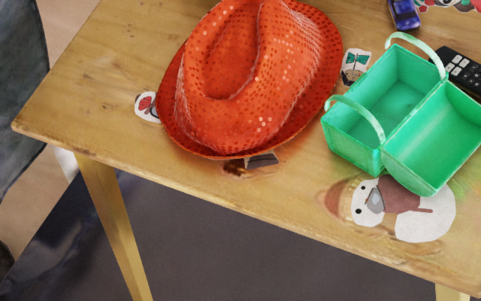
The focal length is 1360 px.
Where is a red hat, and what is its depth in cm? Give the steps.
Pixel: (210, 89)
Edges: (190, 34), (309, 121)
Span in pixels = sqrt((309 - 190)**2 + (121 - 34)**2) = 147 px
Real span ~ 17.3 cm
Depth = focal length * real span / span in pixels = 1360 * 17.3 / 147 = 160.1 cm
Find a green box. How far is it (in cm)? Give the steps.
Pixel: (395, 130)
Edges: (358, 77), (455, 172)
Span in pixels = sqrt((455 - 358)**2 + (172 - 77)**2) = 136 px
Real span ~ 15.4 cm
Depth = focal length * real span / span in pixels = 1360 * 15.4 / 136 = 154.0 cm
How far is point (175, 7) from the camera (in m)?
1.732
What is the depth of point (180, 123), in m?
1.597
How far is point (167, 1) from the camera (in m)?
1.740
